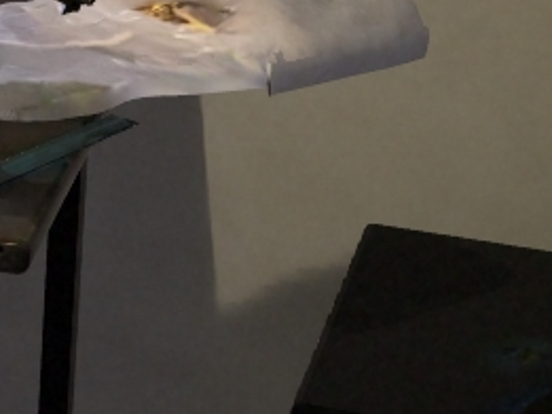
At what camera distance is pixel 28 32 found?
93.12 inches

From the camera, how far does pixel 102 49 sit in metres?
2.351

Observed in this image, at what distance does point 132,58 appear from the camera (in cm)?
234.9

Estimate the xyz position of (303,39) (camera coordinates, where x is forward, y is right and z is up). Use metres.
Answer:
(2.382, 0.026, 0.161)

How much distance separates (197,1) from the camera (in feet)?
7.905

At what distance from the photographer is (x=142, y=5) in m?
2.414

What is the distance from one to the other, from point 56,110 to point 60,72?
0.036 metres

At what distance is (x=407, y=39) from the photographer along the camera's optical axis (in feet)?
8.100

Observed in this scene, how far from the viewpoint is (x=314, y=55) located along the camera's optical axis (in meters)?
2.381

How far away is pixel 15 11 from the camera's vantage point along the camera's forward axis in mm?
2392

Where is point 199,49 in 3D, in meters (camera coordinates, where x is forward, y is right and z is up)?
(2.363, -0.072, 0.150)
